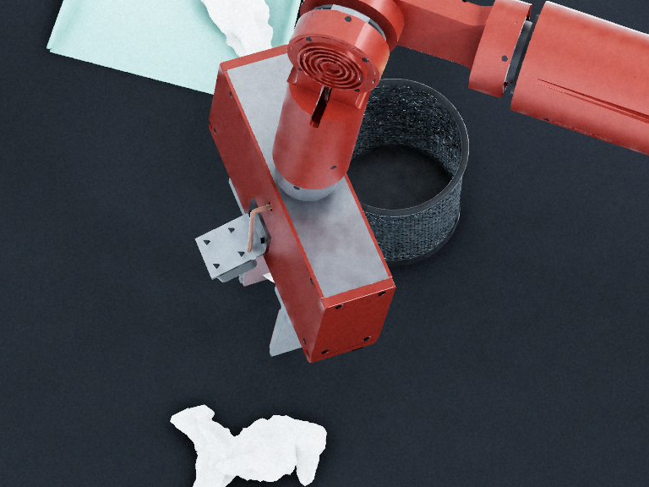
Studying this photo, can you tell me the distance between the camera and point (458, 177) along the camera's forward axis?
176.7cm

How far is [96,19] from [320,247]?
36.9cm

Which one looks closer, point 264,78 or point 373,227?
point 264,78

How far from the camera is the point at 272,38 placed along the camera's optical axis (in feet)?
6.256

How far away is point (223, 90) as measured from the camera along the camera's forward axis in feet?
5.466

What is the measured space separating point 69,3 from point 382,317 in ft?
1.284

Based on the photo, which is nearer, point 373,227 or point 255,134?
point 255,134

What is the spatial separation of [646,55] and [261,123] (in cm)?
25.2

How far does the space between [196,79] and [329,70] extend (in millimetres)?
392

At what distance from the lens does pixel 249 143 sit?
164.6cm

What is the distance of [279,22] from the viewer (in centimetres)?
191.1

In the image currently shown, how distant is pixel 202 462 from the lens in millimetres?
1791

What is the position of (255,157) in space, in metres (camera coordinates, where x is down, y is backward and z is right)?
(-0.048, -1.643, -0.039)

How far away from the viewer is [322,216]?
162.1 cm

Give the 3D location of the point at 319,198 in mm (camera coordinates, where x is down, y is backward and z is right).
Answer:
(-25, -1625, -3)

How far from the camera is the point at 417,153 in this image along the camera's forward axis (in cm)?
187.3

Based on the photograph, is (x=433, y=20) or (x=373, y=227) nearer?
(x=433, y=20)
